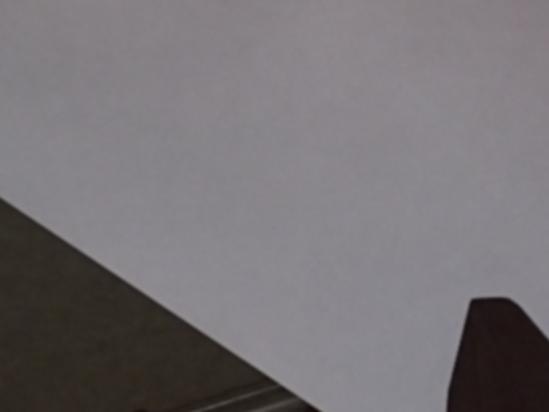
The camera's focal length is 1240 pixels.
<question>Please tell me whether the point at (102, 10) or the point at (309, 381) is farther from the camera. Answer in a sentence.</question>
<answer>Of the point at (102, 10) and the point at (309, 381), the more distant from the viewpoint is the point at (309, 381).</answer>
<question>Which sits further from the lens, the point at (226, 105) or the point at (250, 348)? Answer in a sentence.</question>
<answer>Of the point at (250, 348) and the point at (226, 105), the camera is farther from the point at (250, 348).</answer>
<question>How far does the camera sit from the point at (239, 91)? Answer in a sentence.</question>
<answer>The depth of the point at (239, 91) is 23.0 cm.</answer>
<question>How far is the point at (74, 74) from me, looking through this camera? Answer in a sentence.</question>
<answer>The distance from the camera to the point at (74, 74) is 22.4 cm.</answer>
<question>Determine whether the point at (27, 206) is positioned at a distance of less than 60 cm from the camera.</question>
<answer>Yes</answer>
<question>Determine the distance from the point at (309, 381) to the point at (226, 105). Answer in a sentence.</question>
<answer>The vector from the point at (309, 381) to the point at (226, 105) has a length of 10.9 cm.</answer>
